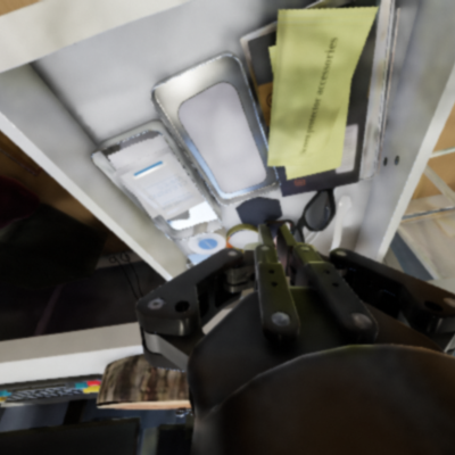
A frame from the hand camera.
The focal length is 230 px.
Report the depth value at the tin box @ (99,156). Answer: Estimated at 23.6 centimetres.
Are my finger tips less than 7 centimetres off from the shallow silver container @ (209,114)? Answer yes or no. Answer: No.
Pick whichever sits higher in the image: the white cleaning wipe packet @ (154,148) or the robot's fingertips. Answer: The white cleaning wipe packet @ (154,148) is higher in the image.
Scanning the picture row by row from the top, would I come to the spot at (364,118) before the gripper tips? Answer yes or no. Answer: Yes.
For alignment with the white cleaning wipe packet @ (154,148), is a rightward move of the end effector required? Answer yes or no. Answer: No.
